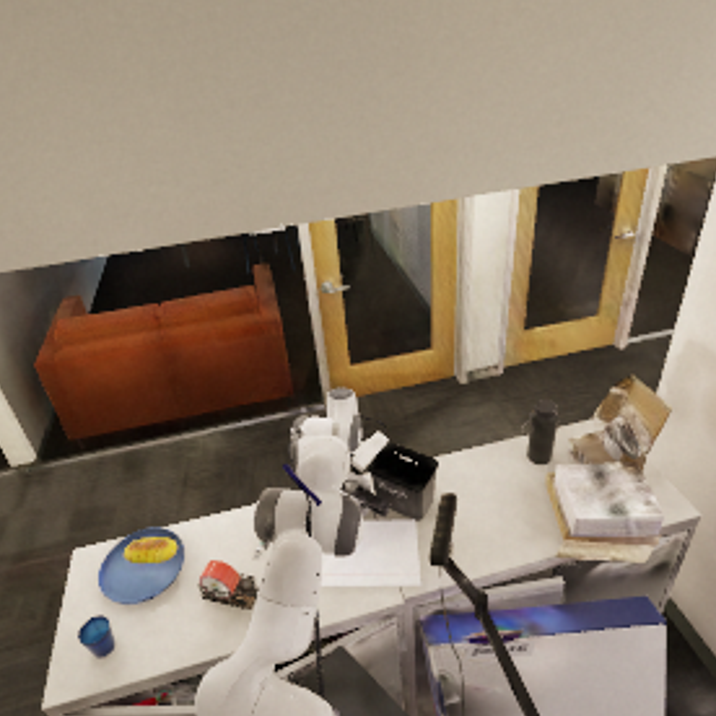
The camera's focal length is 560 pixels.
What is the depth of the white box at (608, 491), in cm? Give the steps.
Real size ≈ 21.0 cm
Opposite edges: (608, 465), (608, 537)
Size in pixels = 537 - 465 = 72 px
Distance = focal length * real size / size in pixels = 560 * 21.0 / 72 = 163.3 cm
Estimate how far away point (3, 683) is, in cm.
244.4
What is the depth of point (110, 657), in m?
1.442
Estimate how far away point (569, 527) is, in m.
1.599
